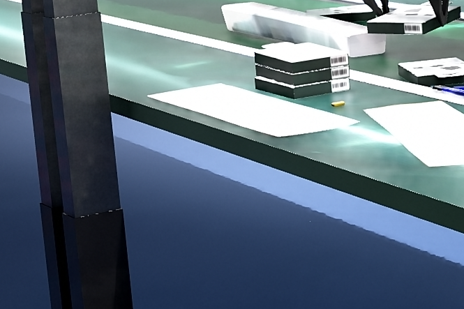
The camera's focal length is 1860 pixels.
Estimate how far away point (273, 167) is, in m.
2.417
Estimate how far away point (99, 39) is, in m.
2.794
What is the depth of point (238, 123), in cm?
257.4
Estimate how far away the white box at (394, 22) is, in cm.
279.0
